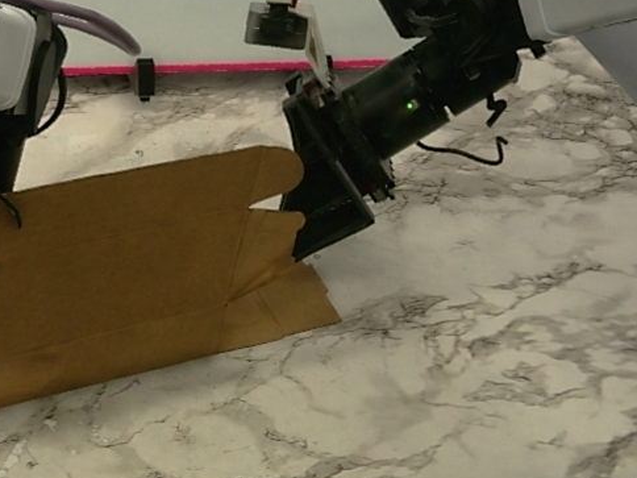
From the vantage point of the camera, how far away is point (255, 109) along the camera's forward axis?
143.2 centimetres

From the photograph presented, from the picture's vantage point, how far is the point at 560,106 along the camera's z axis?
1.519 metres

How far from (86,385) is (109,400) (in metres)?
0.019

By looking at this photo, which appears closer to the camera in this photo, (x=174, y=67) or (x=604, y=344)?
(x=604, y=344)

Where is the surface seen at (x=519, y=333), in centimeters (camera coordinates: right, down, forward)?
(14.8, 7.0, 129.6)

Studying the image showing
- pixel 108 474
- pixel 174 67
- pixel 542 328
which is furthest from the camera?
pixel 174 67

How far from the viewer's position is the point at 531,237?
138.1 centimetres

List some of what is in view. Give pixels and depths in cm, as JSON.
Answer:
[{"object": "brown cardboard box", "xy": [91, 271], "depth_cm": 109.0}]

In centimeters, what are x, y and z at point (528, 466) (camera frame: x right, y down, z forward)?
(14.3, 15.5, 120.0)

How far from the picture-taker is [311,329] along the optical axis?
125.5cm

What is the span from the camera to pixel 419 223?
4.484ft

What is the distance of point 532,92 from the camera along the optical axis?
5.006 ft

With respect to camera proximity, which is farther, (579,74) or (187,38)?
(579,74)

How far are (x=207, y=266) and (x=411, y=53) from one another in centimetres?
20.7

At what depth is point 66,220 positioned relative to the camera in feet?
3.440

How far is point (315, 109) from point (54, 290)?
21.5 centimetres

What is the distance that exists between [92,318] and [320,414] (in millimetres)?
178

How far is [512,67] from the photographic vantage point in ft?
3.799
